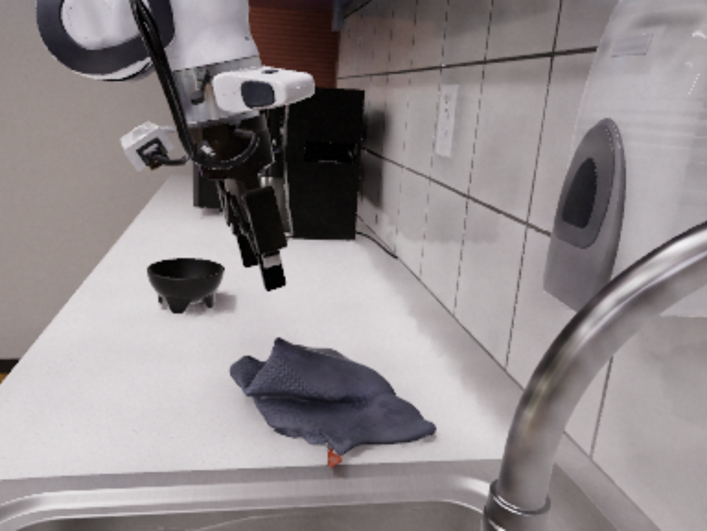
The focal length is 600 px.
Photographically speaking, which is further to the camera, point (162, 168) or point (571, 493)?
point (162, 168)

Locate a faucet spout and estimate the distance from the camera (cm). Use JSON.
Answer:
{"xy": [562, 364], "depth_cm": 19.2}

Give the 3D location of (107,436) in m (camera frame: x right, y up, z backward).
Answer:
(-0.248, -0.172, -0.595)

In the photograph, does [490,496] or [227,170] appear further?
[227,170]

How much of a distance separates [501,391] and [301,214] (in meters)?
0.799

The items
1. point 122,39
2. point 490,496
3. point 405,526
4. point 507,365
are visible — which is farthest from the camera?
point 507,365

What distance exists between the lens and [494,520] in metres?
0.210

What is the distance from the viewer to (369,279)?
1182 mm

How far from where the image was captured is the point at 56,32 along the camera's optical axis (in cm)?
48.0

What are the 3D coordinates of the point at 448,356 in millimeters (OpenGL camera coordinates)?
(133, -129, -847)

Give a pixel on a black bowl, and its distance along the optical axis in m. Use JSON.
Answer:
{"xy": [173, 286], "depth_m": 0.901}

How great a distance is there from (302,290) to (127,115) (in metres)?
1.574

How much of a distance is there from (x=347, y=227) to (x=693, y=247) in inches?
51.03

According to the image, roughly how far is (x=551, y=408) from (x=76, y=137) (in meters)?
2.441

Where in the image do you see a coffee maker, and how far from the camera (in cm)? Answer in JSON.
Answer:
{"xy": [321, 126], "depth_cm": 138.5}

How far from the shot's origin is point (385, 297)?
1079 mm

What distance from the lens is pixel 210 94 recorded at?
524mm

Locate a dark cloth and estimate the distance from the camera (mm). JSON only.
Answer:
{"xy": [339, 395], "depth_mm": 643}

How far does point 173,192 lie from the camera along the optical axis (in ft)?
6.517

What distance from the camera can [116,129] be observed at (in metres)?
2.304

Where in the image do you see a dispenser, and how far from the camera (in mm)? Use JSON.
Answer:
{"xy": [601, 190], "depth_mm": 430}

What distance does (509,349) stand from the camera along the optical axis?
800mm
